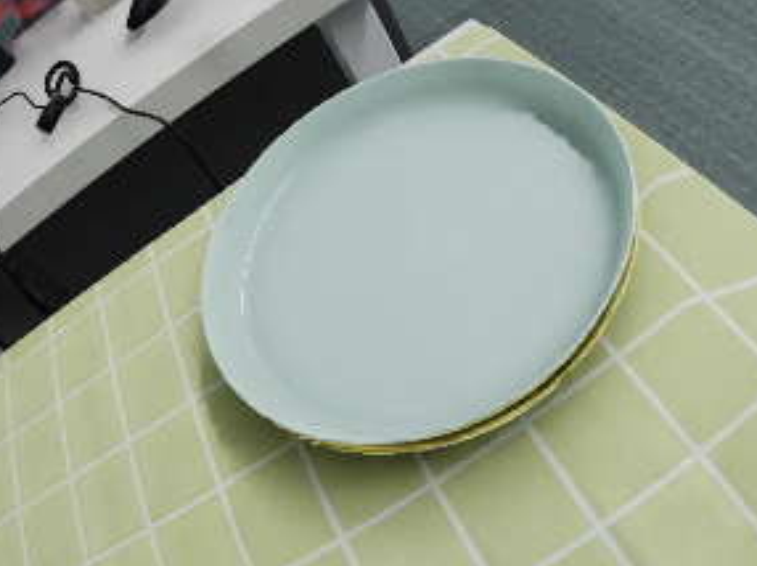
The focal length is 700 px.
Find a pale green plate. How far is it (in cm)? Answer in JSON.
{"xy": [512, 236], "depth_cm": 26.9}
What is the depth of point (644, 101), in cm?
129.9
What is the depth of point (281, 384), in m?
0.264
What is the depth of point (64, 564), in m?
0.257
